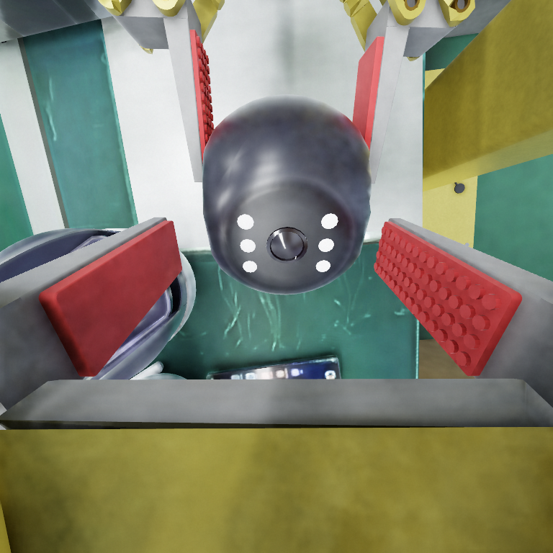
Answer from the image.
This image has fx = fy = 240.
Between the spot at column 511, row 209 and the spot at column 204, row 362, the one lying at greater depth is the spot at column 511, row 209.
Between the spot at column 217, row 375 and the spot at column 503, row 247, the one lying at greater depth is the spot at column 503, row 247.
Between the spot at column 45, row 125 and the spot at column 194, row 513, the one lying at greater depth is the spot at column 45, row 125.
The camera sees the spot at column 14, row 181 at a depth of 27.3 cm.
